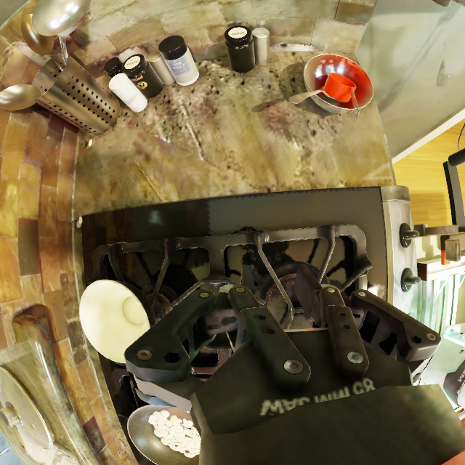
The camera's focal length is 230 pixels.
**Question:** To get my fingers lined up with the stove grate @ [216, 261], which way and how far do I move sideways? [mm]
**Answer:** Left by 54 mm

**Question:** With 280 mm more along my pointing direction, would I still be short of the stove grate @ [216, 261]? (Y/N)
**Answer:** N

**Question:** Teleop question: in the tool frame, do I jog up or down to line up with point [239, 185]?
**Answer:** Up

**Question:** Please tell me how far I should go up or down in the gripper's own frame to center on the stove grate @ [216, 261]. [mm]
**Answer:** Down by 55 mm

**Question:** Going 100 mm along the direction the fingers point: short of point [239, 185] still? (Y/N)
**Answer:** Y

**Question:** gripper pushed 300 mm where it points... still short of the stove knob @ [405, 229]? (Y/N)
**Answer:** N

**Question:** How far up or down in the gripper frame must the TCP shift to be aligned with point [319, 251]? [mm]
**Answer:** Down by 46 mm

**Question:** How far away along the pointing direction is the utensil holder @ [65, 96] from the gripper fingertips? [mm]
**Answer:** 164 mm

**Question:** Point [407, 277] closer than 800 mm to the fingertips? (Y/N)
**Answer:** Y

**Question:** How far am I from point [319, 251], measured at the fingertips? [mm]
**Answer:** 210 mm

